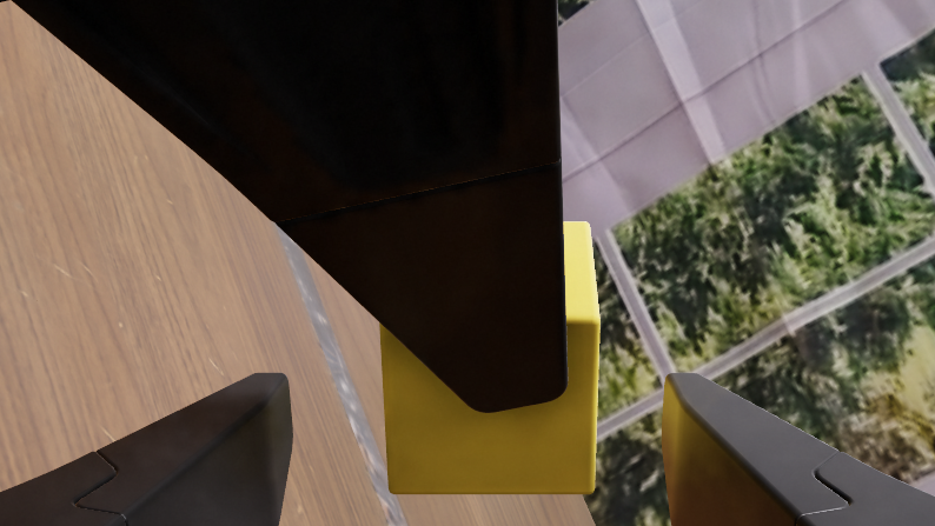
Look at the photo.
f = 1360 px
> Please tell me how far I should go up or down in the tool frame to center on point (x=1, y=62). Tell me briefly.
It's 0.089 metres down in the gripper's frame.
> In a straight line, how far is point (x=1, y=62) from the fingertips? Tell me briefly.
Point (x=1, y=62) is located 0.420 metres from the end effector's fingertips.
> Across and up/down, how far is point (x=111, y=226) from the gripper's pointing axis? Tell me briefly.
The gripper should go 0.153 metres left and 0.148 metres down.
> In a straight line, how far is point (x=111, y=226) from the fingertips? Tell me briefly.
Point (x=111, y=226) is located 0.401 metres from the end effector's fingertips.
